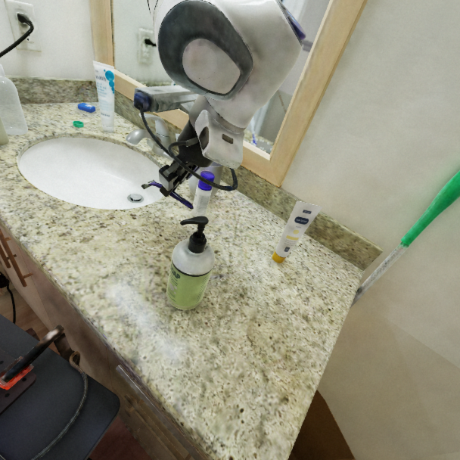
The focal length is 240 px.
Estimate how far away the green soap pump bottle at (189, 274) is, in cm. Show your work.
True size: about 6.4 cm
Endpoints: (169, 270), (208, 279)
Size in the image = sqrt((208 - 169)^2 + (279 - 270)^2) = 40 px
Depth = focal length * true size / size in the image = 240 * 6.4 / 40 = 38.4 cm
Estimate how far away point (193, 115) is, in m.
0.377
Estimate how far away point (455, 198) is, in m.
0.462
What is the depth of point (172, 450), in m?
0.462
